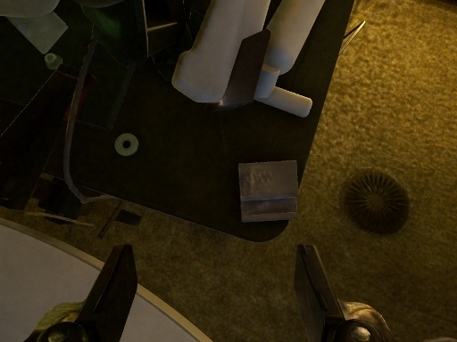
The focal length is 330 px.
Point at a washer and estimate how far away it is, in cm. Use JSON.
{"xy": [134, 145], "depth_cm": 26.5}
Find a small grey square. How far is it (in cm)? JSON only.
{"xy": [279, 185], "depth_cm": 24.4}
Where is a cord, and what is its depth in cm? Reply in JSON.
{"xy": [64, 166], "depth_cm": 23.6}
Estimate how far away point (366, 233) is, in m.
1.033
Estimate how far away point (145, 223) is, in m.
1.046
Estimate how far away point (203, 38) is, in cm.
22.0
